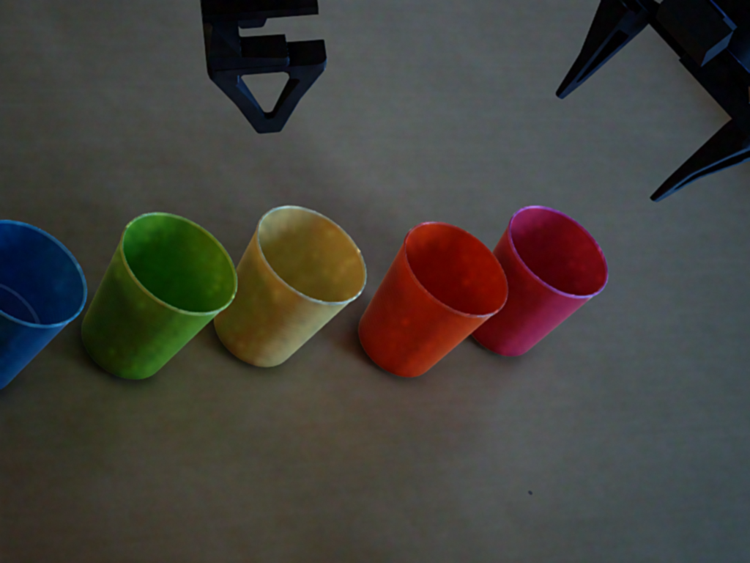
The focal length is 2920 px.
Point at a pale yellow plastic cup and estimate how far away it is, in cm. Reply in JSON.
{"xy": [302, 295], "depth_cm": 174.5}
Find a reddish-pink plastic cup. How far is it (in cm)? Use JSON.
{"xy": [540, 242], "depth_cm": 193.9}
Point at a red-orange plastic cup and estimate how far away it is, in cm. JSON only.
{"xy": [463, 276], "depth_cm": 187.6}
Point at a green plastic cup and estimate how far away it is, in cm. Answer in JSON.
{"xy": [147, 327], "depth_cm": 170.1}
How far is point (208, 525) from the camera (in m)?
1.71
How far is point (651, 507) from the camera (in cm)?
191.3
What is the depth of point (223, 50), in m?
1.64
